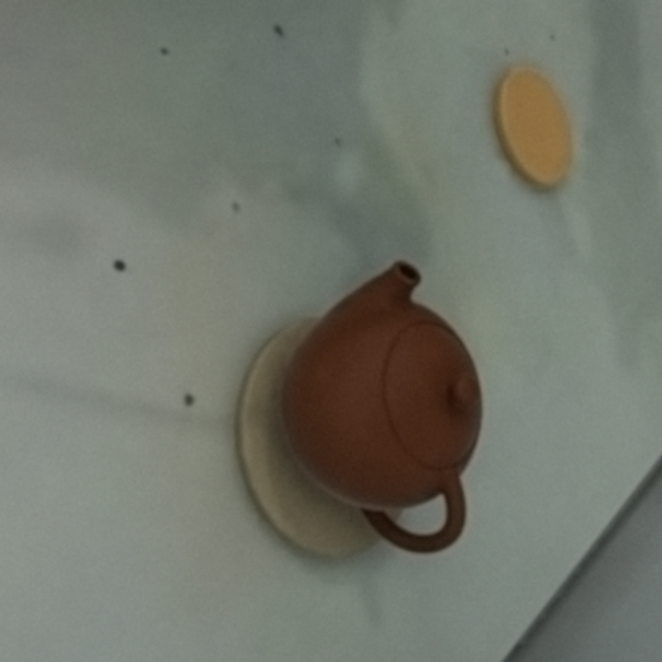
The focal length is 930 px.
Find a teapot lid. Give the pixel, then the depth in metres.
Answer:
(422, 373), 0.355 metres

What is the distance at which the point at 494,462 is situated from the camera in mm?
497

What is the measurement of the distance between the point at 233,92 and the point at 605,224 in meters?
0.307

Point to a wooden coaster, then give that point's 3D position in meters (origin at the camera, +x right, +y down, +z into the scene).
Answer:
[531,131], at (0.120, -0.119, 0.563)

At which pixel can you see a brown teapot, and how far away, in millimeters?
[334,402], 349 millimeters

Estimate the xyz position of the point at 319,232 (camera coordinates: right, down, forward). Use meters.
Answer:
(-0.005, -0.046, 0.435)

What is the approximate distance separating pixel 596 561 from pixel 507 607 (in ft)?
0.281

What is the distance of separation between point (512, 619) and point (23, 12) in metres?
0.367

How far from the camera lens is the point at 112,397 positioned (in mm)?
345

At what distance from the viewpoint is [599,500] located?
22.09 inches

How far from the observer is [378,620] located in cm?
41.9

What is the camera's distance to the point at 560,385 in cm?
55.2

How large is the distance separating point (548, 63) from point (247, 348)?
0.325 metres

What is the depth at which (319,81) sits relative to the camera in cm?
45.2

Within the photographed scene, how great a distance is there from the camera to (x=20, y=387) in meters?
0.321

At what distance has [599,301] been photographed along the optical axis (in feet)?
1.964

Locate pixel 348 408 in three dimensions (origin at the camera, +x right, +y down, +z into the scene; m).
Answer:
(0.006, 0.029, 0.348)
